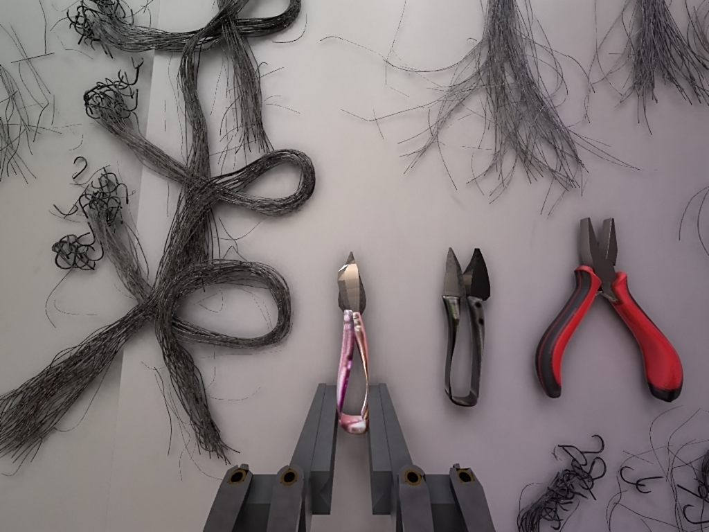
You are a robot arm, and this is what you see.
Question: Sideways, where's the dark thread snips at (478, 273) compared to the fingertips?
Answer: 0.085 meters right

Question: So if I just push forward from here, do I pass within 0.05 meters of the red handled pliers at (548, 354)?
Answer: No

Question: Point the gripper at the dark thread snips at (478, 273): going by the camera picture, up or down?
Answer: Up

Question: Along the tool's pointing axis, how far past the tip is the red handled pliers at (548, 354)?
Answer: 0.007 meters

